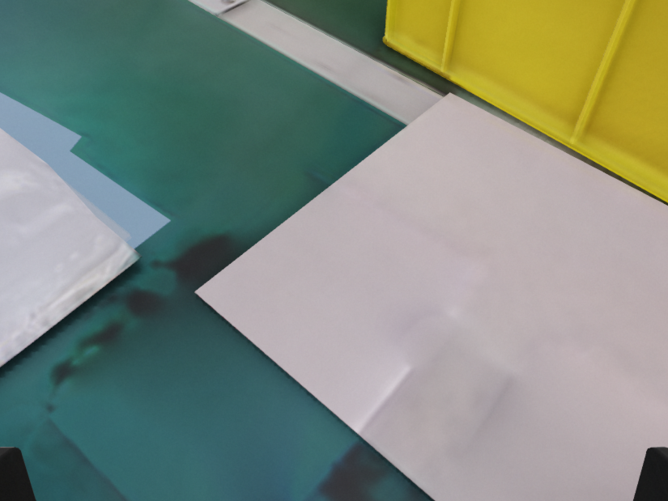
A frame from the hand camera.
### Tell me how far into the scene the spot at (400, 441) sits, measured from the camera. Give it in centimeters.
23.0 centimeters

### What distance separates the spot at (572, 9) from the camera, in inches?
11.8 inches

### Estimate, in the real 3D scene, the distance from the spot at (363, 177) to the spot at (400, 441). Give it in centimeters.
14.3 centimeters

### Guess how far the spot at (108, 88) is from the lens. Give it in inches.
14.6 inches

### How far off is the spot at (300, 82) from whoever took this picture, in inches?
14.8 inches

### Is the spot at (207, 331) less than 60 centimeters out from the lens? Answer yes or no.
yes

